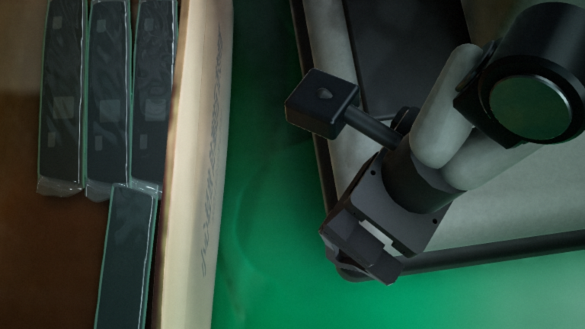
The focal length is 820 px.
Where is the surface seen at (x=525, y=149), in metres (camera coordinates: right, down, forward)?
(0.150, -0.010, 0.526)

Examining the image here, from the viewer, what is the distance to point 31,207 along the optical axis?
1.03 metres

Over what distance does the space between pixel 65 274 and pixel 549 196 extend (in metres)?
0.57

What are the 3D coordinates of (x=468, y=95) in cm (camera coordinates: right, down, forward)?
(10.9, -4.3, 50.7)

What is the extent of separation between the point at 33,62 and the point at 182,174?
1.939 feet

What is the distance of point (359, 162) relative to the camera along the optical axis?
876 mm

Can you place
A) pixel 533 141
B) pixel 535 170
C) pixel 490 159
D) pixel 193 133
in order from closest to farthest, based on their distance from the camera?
pixel 533 141
pixel 490 159
pixel 193 133
pixel 535 170

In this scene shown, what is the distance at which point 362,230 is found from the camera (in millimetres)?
593

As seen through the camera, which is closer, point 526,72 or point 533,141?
point 526,72

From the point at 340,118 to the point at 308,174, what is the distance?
499mm

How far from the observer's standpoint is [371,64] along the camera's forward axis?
35.65 inches

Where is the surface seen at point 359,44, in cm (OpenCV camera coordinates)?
(7.4, -13.4, 91.4)

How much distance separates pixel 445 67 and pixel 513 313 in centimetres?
57.5

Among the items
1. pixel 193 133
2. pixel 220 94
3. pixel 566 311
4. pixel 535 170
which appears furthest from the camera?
pixel 566 311

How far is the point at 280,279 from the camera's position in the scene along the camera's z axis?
1024 millimetres

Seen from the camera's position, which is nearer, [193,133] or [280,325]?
[193,133]

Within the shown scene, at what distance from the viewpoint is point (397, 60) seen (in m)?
0.91

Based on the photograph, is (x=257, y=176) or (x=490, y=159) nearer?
(x=490, y=159)

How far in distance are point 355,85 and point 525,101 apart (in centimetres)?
16.4

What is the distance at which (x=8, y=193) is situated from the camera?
103.5cm

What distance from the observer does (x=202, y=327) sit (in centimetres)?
88.2

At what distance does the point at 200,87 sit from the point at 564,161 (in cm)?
40.2

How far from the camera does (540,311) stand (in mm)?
1017
